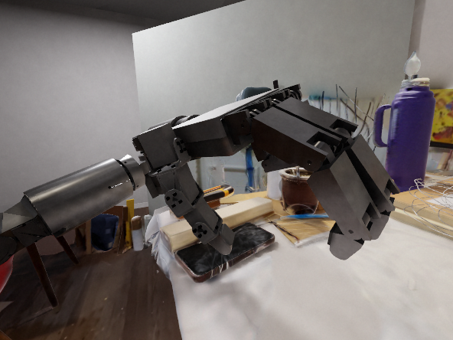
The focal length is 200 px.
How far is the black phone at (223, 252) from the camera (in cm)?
34.2
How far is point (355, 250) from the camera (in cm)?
13.4
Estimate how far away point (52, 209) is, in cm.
24.6
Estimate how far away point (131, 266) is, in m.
1.764
